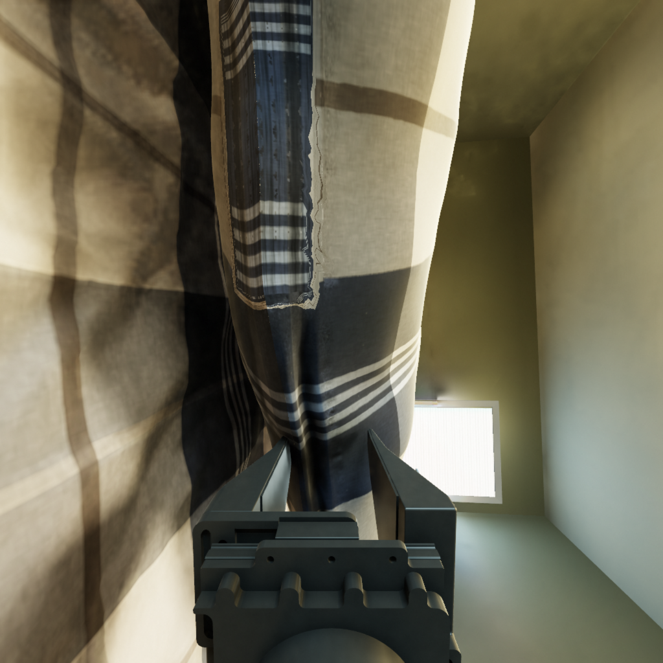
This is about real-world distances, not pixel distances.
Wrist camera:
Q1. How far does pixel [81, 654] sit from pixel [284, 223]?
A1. roughly 0.192 m

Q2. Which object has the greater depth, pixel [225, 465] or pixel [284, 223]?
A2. pixel [225, 465]

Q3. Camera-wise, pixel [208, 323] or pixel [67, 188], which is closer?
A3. pixel [67, 188]

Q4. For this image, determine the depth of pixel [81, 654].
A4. roughly 0.115 m

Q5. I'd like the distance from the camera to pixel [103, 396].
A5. roughly 0.133 m

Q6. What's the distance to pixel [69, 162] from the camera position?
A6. roughly 0.120 m

